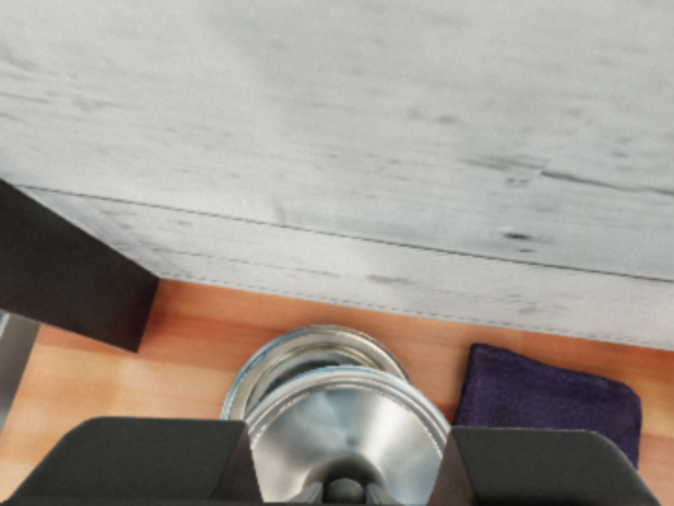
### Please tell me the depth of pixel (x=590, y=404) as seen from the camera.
Close to 22.2 cm.

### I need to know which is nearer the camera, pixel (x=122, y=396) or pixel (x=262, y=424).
Pixel (x=262, y=424).

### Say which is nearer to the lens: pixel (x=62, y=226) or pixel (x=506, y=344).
I'd say pixel (x=62, y=226).

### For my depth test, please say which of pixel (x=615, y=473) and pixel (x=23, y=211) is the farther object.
My answer is pixel (x=23, y=211).

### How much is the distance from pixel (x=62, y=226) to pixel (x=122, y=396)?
Roughly 11.1 cm.

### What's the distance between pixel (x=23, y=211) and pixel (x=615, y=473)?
They're about 18.1 cm apart.

